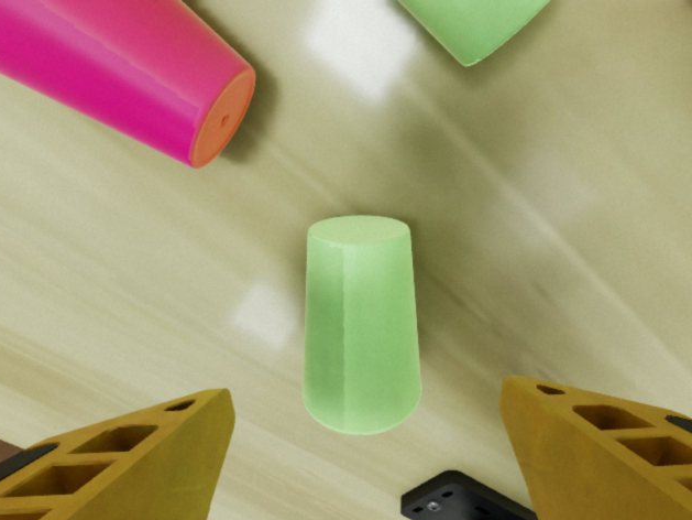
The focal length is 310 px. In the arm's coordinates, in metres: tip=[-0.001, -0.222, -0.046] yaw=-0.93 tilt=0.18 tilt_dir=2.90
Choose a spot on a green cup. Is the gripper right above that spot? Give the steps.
Green cup: pixel (375, 325)
Where the gripper would land: (376, 327)
Error right in the picture ≈ 0.000 m
Error up in the picture ≈ 0.000 m
Picture right, in the arm's axes = (cos(yaw), sin(yaw)) = (cos(-0.93), sin(-0.93)) = (0.598, -0.802)
Picture up, in the arm's axes = (-sin(yaw), cos(yaw)) = (0.802, 0.598)
Move = error right × picture right + error up × picture up = 0.000 × (0.598, -0.802) + 0.000 × (0.802, 0.598) = (0.000, 0.000) m
Goal = tip + move = (-0.001, -0.222) + (0.000, 0.000) = (-0.001, -0.222) m
Length of the move = √(0.000² + 0.000²) = 0.000 m
Lined up (within 0.02 m)? 0.000 < 0.02, so yes
